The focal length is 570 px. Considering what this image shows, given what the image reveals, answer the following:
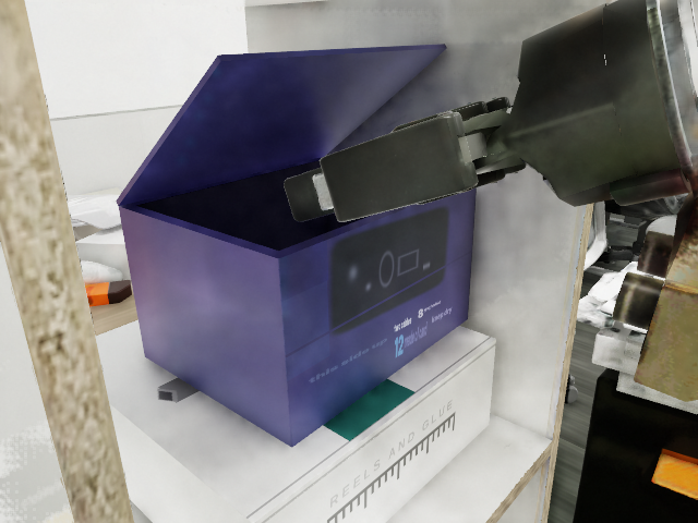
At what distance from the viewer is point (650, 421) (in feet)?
3.201

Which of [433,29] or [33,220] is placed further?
[433,29]

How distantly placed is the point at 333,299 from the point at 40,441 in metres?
0.172

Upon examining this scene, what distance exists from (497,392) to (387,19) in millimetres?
272

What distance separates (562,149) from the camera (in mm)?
206

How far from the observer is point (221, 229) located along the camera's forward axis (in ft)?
1.257

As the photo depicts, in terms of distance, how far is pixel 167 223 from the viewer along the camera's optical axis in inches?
11.79

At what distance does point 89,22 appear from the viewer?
3.766 feet

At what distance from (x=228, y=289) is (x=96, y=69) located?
1096 millimetres

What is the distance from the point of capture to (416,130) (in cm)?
19.8

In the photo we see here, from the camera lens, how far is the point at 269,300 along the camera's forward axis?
0.260 meters

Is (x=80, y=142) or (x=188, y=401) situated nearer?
(x=188, y=401)

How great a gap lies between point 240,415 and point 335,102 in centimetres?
19.3

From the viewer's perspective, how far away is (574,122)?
0.656 ft

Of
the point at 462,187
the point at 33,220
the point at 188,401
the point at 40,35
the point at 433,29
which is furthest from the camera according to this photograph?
the point at 40,35

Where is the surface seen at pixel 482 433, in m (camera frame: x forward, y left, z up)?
(0.400, -0.094, -0.121)

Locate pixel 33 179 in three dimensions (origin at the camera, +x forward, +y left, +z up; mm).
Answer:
(100, 56, 15)
